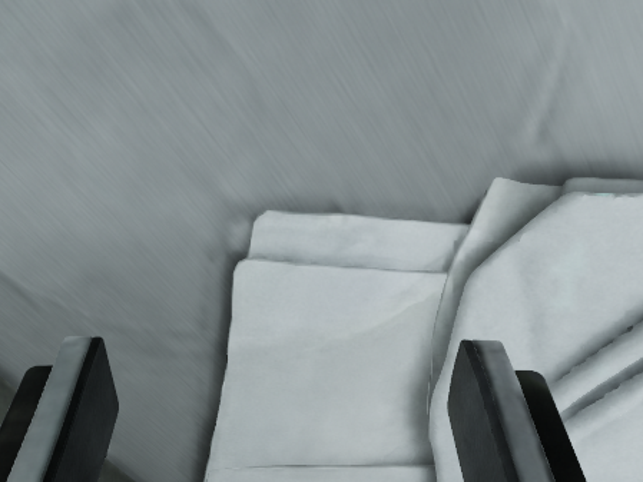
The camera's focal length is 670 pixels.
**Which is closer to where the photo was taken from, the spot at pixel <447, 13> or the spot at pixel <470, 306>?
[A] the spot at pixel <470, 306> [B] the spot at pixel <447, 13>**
[B]

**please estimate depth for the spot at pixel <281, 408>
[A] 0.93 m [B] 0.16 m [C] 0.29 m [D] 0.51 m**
[C]

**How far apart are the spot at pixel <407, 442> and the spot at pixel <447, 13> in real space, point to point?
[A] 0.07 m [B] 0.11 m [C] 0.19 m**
[C]

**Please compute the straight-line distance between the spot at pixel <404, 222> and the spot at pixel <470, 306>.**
0.04 m

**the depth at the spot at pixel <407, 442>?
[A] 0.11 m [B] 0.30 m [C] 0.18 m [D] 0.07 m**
[B]

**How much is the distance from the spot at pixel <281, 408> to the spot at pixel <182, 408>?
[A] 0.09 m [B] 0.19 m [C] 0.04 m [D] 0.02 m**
[C]

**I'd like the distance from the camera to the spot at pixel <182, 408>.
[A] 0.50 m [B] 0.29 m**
[B]

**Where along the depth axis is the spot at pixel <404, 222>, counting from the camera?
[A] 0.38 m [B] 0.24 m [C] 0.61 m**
[B]

